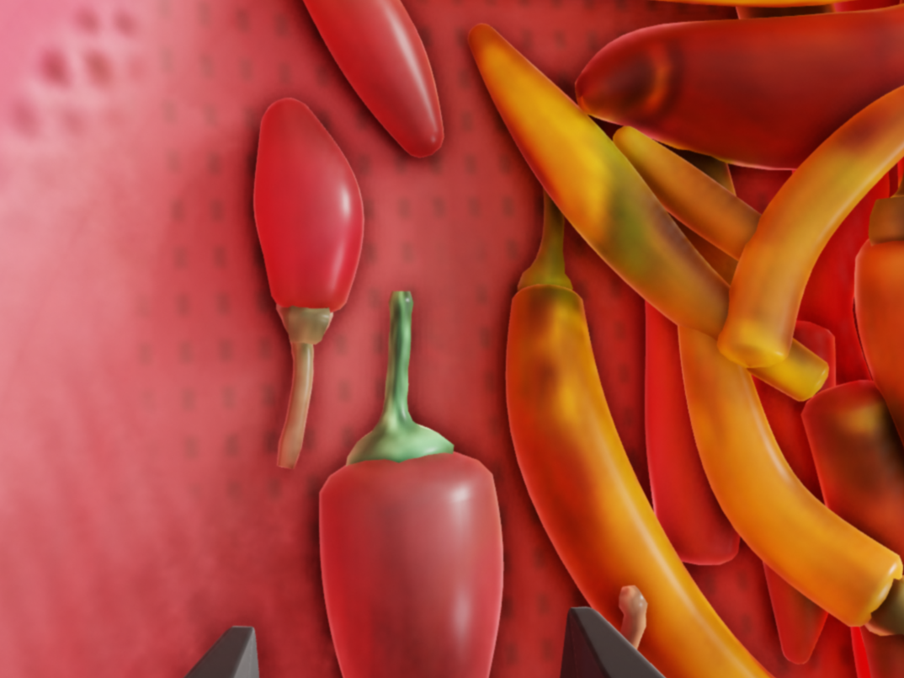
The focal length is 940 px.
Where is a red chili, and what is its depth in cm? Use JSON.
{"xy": [428, 598], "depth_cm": 11.3}
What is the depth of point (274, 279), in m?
0.128
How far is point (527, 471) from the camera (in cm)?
13.3
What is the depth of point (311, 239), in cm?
12.5
